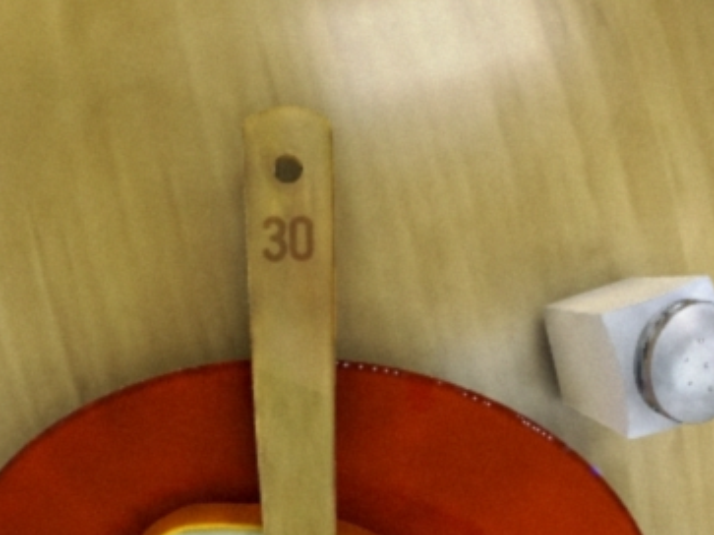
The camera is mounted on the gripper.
Estimate the distance between the camera and the wooden spatula at 290,404.
A: 35.0 cm B: 70.7 cm C: 17.4 cm D: 8.6 cm
C
Camera distance of the white shaker at 604,390?
A: 33.1 cm B: 8.9 cm C: 17.1 cm
C
From this vantage point, how far off is the spot at 573,368?
A: 7.9 cm B: 19.4 cm C: 5.1 cm D: 12.4 cm
B
